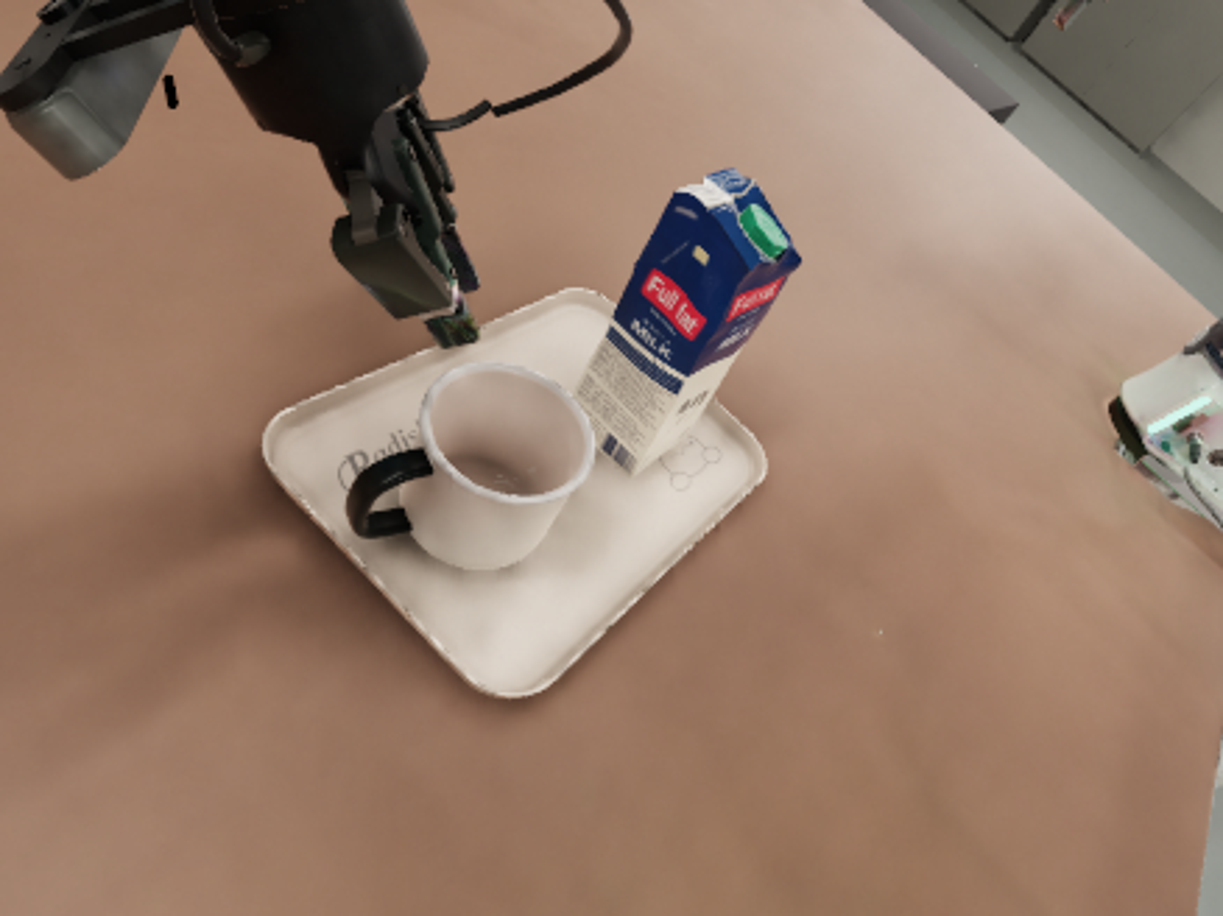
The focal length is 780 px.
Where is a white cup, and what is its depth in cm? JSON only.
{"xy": [490, 420], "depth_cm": 47.9}
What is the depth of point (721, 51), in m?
1.136
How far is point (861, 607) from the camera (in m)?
0.600
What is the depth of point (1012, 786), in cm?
56.5
